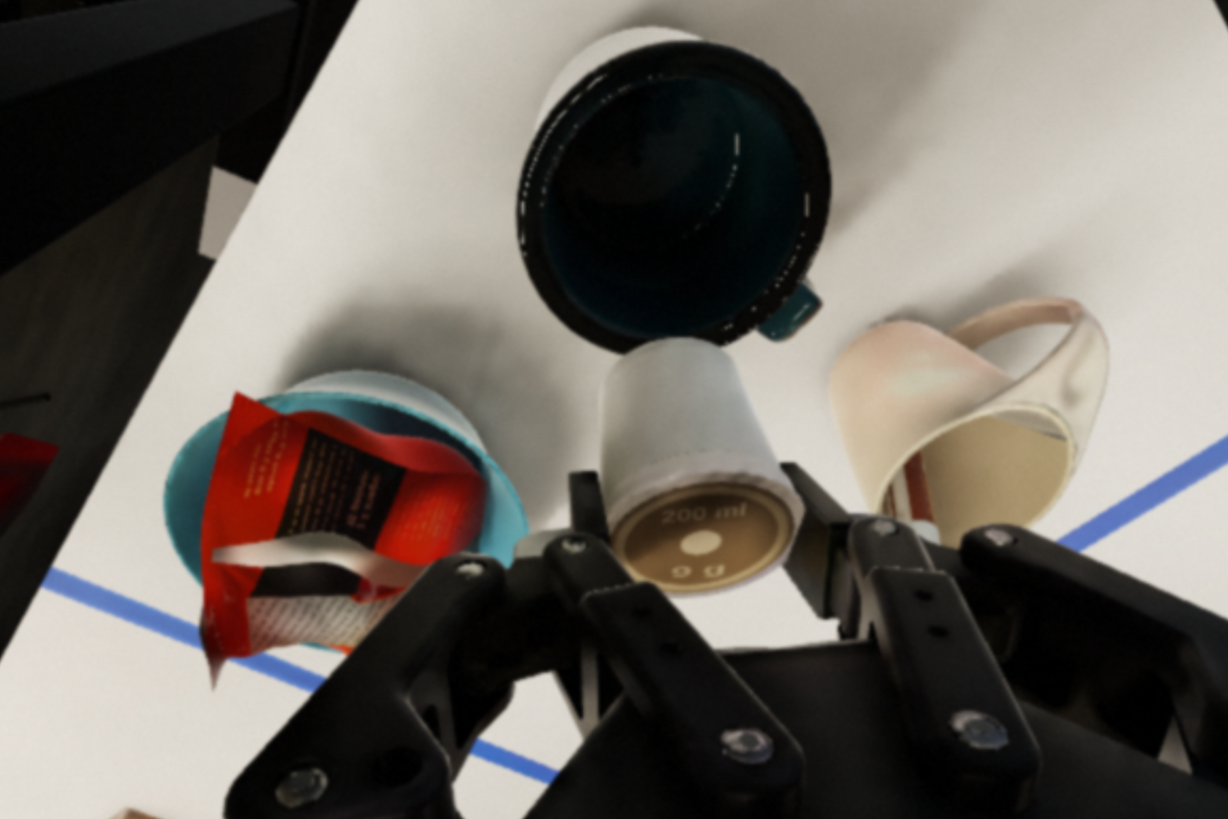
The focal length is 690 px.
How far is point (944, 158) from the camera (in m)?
0.309
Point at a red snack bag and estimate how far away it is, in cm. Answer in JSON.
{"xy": [323, 529], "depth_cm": 29.9}
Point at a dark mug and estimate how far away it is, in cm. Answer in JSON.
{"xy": [656, 215], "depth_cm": 30.5}
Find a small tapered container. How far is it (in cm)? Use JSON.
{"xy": [692, 459], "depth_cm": 14.0}
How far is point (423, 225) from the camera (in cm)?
31.7
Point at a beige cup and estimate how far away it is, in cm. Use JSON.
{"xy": [989, 429], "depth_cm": 33.2}
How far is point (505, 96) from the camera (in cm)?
28.7
